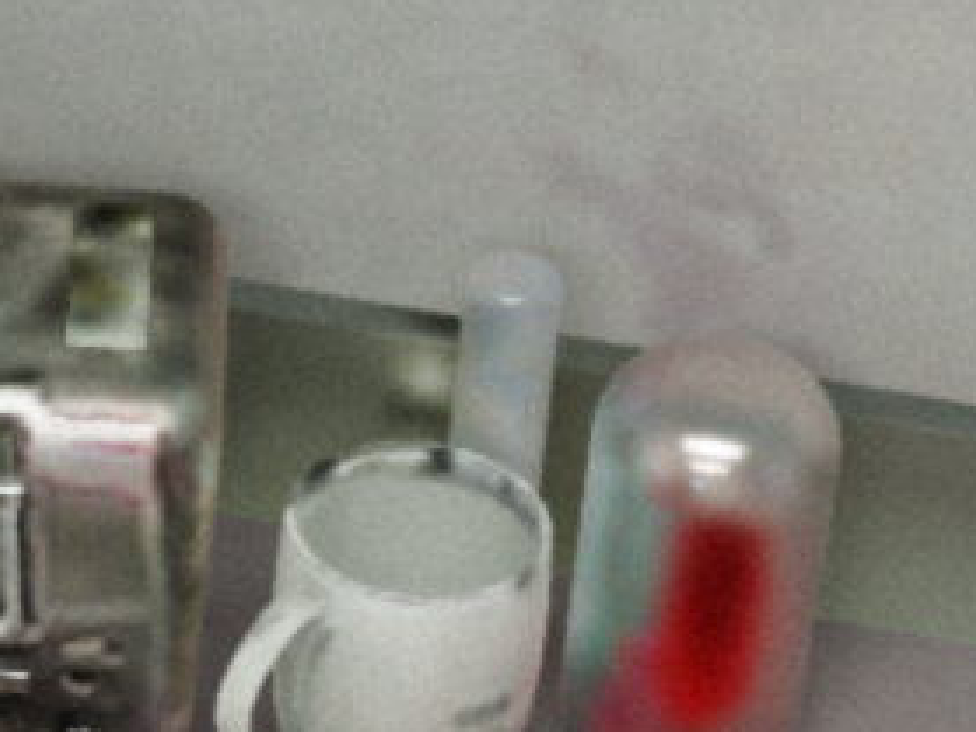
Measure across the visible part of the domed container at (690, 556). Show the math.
Actual size ≈ 8.9 cm
Edge pixels: (577, 543), (821, 573)
Apparent size = √((821 − 577)² + (573 − 543)²) = 246 px
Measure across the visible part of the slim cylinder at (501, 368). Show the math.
Actual size ≈ 3.4 cm
Edge pixels: (458, 363), (552, 374)
Apparent size = √((552 − 458)² + (374 − 363)²) = 95 px
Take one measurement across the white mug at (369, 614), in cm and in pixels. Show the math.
Actual size ≈ 10.0 cm
Edge pixels: (276, 582), (538, 674)
Apparent size = √((538 − 276)² + (674 − 582)²) = 278 px
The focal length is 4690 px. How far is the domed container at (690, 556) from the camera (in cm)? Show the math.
Distance = focal length × actual size / apparent size = 4690 × 8.9 / 246 = 169.7 cm
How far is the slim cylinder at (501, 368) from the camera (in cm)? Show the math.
Distance = focal length × actual size / apparent size = 4690 × 3.4 / 95 = 167.9 cm
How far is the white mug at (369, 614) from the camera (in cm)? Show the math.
Distance = focal length × actual size / apparent size = 4690 × 10.0 / 278 = 168.7 cm
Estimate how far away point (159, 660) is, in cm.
165.1
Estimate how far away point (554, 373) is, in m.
1.778
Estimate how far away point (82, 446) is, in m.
1.597
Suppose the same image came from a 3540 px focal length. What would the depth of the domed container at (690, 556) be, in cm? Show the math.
Distance = focal length × actual size / apparent size = 3540 × 8.9 / 246 = 128.1 cm
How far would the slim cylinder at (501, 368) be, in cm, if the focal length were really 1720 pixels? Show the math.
Distance = focal length × actual size / apparent size = 1720 × 3.4 / 95 = 61.6 cm
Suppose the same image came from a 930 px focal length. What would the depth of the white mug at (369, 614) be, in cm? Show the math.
Distance = focal length × actual size / apparent size = 930 × 10.0 / 278 = 33.5 cm
